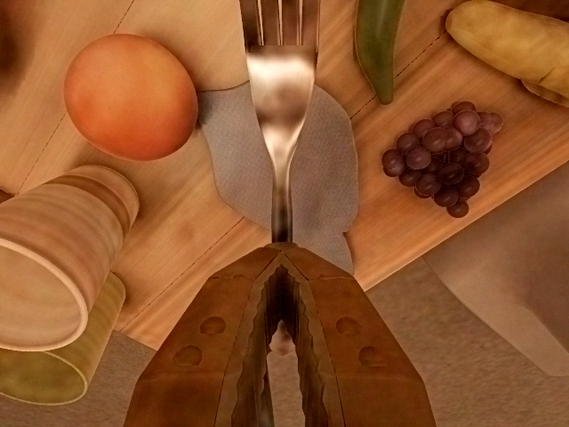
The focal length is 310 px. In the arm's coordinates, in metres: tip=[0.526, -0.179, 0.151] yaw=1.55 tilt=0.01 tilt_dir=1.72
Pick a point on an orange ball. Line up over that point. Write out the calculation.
Orange ball: at (139, 81)
Spot straight below the gripper: (281, 160)
Error right in the picture ~ -0.071 m
Error up in the picture ~ 0.066 m
Picture right, in the arm's axes = (cos(yaw), sin(yaw)) = (cos(1.55), sin(1.55)) = (0.021, 1.000)
Picture up, in the arm's axes = (-sin(yaw), cos(yaw)) = (-1.000, 0.021)
Move = error right * picture right + error up * picture up = -0.071 * (0.021, 1.000) + 0.066 * (-1.000, 0.021) = (-0.067, -0.070) m
Goal = tip + move = (0.526, -0.179) + (-0.067, -0.070) = (0.459, -0.249) m
Length of the move = sqrt((-0.067)**2 + (-0.070)**2) = 0.097 m
Lined up to begin with (within 0.02 m)? 0.097 >= 0.02, so no
